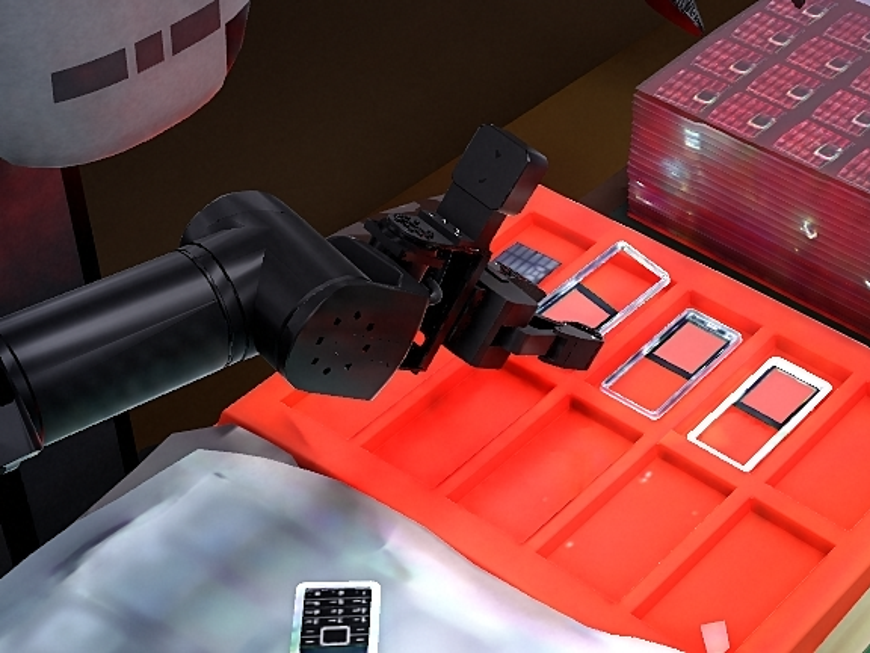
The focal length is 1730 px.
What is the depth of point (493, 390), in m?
1.37
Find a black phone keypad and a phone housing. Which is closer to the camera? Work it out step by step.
Black phone keypad: pixel (337, 625), depth: about 115.8 cm
Phone housing: pixel (568, 303), depth: about 136.3 cm
Comparison: 115.8 < 136.3
Closer to the camera: black phone keypad
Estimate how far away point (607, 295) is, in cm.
145.9
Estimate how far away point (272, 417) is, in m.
1.32
